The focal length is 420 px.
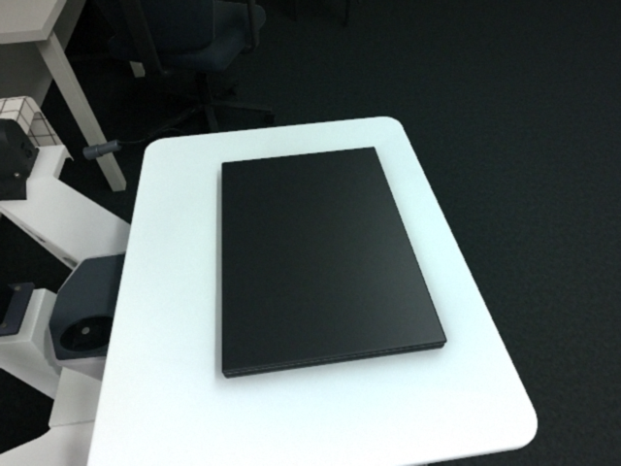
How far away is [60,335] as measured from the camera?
528 mm

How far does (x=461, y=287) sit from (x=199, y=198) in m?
0.367

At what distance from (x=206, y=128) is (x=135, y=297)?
169.8cm

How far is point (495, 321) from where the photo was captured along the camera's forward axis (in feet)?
4.440

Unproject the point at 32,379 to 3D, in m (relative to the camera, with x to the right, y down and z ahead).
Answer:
(-0.381, 0.200, 0.578)

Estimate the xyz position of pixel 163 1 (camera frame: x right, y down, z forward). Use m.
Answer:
(-0.478, -0.753, 1.370)

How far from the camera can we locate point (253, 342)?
1.418 ft

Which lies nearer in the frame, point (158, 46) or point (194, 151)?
point (194, 151)

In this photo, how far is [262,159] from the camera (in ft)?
2.030

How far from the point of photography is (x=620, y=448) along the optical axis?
1109 mm

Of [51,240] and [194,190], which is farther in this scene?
[51,240]

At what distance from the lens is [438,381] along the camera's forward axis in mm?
422

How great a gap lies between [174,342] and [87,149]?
0.457 metres

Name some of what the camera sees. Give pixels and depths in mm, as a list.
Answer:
- laptop computer [296, 302]: 462 mm

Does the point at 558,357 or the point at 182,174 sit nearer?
the point at 182,174

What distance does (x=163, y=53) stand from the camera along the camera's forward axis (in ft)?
5.163

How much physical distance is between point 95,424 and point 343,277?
0.943ft

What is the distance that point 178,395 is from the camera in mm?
418
